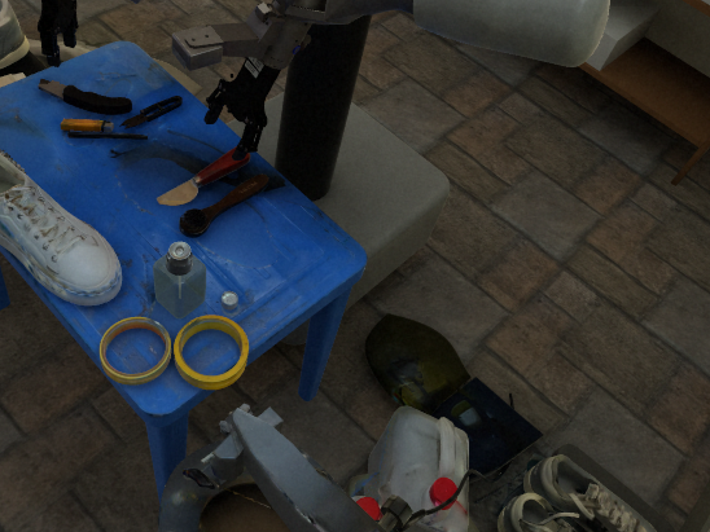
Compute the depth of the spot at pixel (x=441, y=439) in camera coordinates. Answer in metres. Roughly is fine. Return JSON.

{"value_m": 1.2}

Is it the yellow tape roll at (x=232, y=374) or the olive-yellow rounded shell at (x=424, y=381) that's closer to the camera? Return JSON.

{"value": "yellow tape roll"}

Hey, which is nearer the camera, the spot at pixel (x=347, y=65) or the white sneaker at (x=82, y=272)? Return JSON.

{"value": "white sneaker at (x=82, y=272)"}

